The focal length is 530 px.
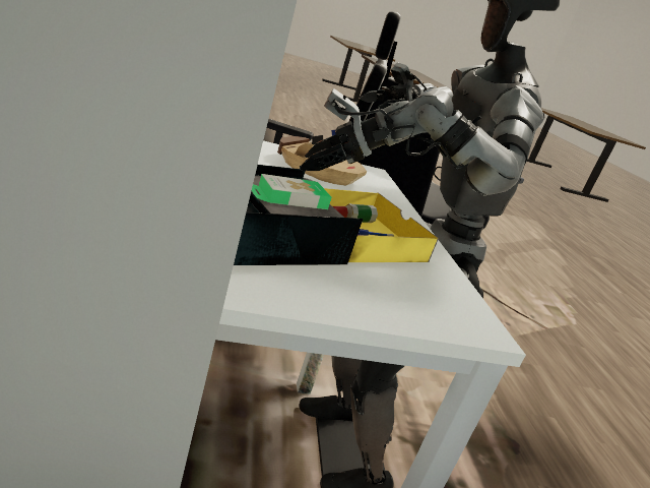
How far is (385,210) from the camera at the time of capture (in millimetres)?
1039

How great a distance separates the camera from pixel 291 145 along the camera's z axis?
4.076 ft

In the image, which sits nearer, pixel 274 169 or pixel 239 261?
pixel 239 261

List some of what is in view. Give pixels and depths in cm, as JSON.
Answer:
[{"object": "bottle", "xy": [370, 210], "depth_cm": 100.5}]

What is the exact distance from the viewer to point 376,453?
1.329 meters

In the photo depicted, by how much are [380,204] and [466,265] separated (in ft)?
0.866

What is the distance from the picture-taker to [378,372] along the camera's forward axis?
1.194 metres

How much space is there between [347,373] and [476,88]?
0.866m

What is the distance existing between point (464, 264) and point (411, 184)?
3.364ft

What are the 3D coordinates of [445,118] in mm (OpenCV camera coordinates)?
(186, -194, 812)

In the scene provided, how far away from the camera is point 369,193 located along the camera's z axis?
104.9 cm

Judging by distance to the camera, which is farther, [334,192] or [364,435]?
[364,435]

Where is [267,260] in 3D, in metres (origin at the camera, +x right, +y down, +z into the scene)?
(-0.083, 0.024, 0.758)

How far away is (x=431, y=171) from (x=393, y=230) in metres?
1.134

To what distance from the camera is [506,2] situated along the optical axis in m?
0.964

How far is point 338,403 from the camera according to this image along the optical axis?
165.7cm

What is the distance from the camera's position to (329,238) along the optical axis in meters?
0.794

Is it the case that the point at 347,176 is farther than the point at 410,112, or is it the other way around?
the point at 347,176
